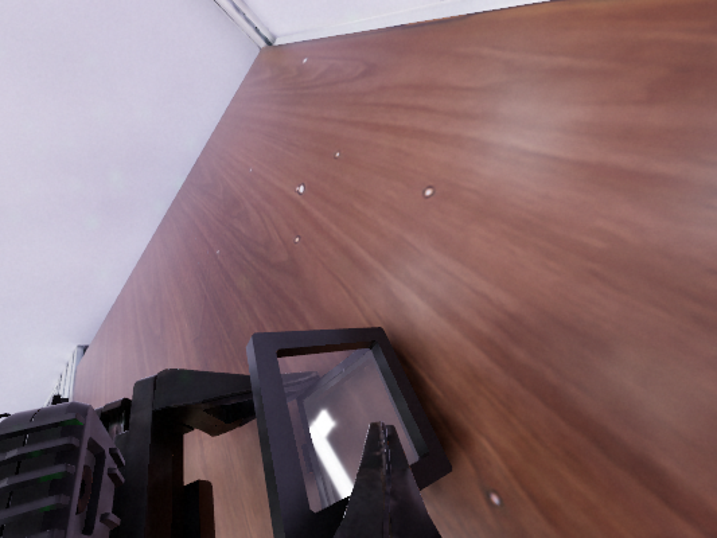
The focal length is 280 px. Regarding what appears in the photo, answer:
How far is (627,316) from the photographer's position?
0.10 m

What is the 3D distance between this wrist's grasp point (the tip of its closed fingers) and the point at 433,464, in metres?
0.03

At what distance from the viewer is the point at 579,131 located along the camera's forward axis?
0.13 m

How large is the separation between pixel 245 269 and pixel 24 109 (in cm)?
47.1

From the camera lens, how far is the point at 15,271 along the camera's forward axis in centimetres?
50.5

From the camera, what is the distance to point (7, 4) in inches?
15.05

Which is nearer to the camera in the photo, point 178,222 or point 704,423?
point 704,423

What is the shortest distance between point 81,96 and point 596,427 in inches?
28.06

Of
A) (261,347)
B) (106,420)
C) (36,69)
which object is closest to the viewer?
(261,347)

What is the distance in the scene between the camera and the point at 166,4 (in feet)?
1.51

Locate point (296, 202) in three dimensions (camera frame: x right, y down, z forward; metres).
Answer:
(-0.057, -0.063, 0.265)

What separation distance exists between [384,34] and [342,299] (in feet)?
0.85

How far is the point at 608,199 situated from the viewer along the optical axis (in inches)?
4.53

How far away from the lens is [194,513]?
14.3 centimetres

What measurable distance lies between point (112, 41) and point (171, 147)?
0.16 m

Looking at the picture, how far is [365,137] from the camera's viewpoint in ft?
0.76

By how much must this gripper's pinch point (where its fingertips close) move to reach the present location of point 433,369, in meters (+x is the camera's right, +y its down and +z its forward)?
(0.031, -0.005, 0.048)

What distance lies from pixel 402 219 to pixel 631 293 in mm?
116

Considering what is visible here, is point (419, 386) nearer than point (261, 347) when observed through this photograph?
No

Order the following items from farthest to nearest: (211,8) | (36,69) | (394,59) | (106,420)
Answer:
(211,8) → (36,69) → (394,59) → (106,420)

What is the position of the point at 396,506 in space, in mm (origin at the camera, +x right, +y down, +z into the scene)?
(8, 49, 57)

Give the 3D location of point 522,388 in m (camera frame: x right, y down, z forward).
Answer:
(0.069, 0.050, 0.113)

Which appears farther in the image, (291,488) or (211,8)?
(211,8)

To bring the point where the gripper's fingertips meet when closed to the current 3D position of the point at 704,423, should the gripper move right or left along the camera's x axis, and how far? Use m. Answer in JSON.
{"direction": "right", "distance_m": 0.100}

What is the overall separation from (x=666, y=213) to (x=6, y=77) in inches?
28.61

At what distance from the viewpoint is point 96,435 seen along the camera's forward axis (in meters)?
0.08

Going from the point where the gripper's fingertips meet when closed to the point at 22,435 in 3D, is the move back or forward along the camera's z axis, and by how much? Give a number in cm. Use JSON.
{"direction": "back", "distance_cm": 2.9}
